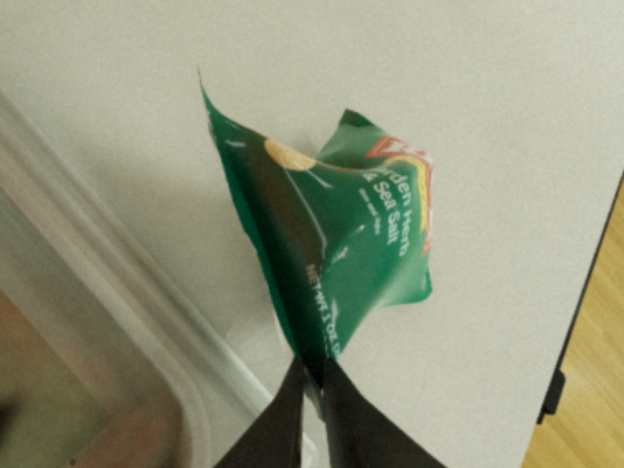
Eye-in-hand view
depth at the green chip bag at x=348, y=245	0.104 metres.
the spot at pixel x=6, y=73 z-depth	0.155 metres.
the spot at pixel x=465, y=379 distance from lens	0.212 metres.
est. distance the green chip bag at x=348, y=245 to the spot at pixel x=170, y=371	0.108 metres.
